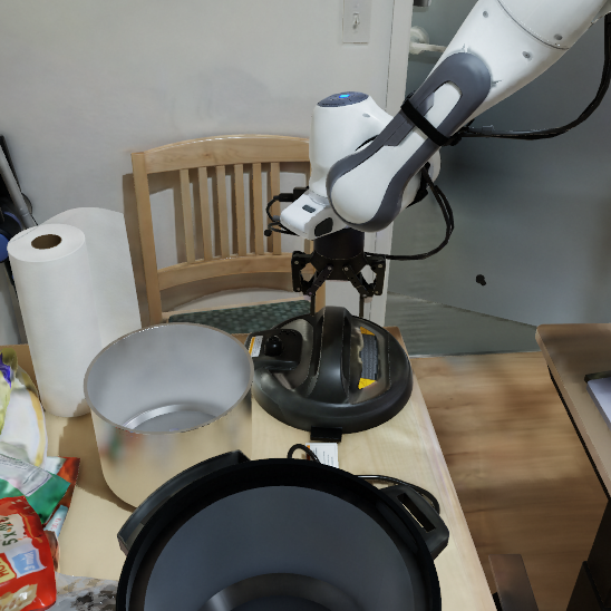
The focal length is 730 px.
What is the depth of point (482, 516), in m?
1.894
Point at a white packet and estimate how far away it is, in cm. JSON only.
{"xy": [29, 435], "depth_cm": 103.5}
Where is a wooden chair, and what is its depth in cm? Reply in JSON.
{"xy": [190, 152], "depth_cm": 175.0}
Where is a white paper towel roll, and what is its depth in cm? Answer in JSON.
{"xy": [58, 265], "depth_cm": 97.5}
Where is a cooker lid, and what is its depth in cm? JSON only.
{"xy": [331, 354], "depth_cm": 110.7}
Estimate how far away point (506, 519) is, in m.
1.889
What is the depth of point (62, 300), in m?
1.003
